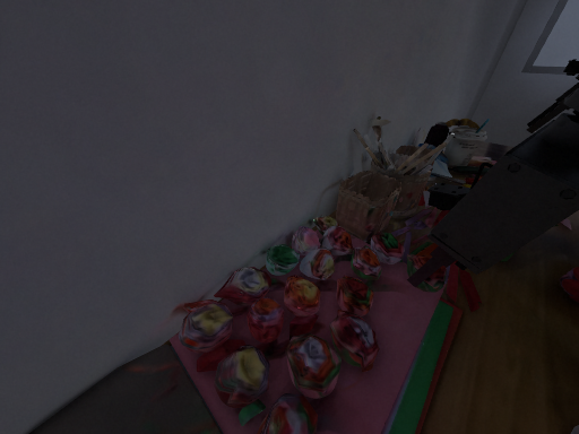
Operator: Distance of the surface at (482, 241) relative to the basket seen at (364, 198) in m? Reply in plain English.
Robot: My estimate is 0.211 m.
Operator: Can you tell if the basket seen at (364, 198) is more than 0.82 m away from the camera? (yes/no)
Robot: no
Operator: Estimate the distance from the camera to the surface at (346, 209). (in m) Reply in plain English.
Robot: It's 0.396 m away.
